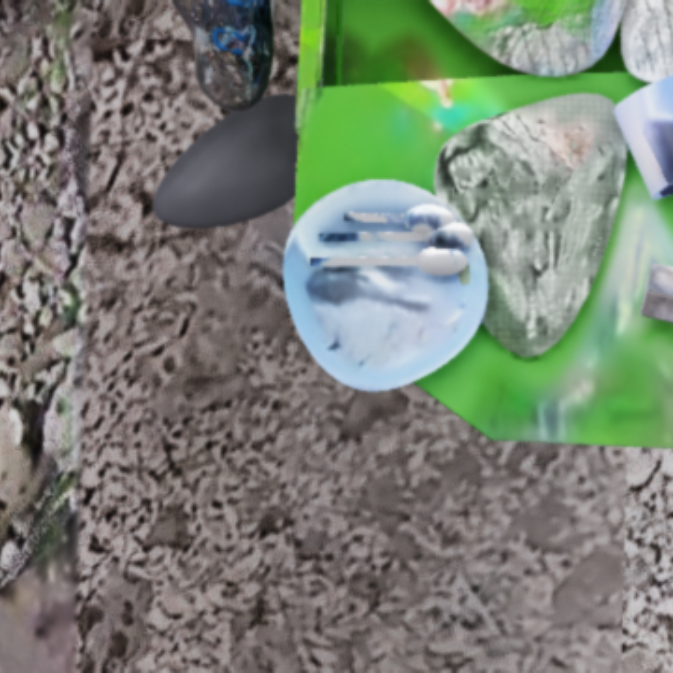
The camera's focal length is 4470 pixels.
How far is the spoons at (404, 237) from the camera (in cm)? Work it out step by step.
True span ≈ 13.0 cm
Edge pixels: (344, 233), (472, 242)
Span in the image = √((472 − 344)² + (242 − 233)²) = 128 px
Distance = focal length × true span / span in the image = 4470 × 13.0 / 128 = 454.0 cm
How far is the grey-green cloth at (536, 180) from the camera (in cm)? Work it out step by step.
True span ≈ 20.8 cm
Edge pixels: (511, 110), (581, 304)
Span in the image = √((581 − 511)² + (304 − 110)²) = 206 px
Distance = focal length × true span / span in the image = 4470 × 20.8 / 206 = 451.3 cm
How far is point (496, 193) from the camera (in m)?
4.50
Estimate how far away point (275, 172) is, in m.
5.10
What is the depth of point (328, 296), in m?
4.51
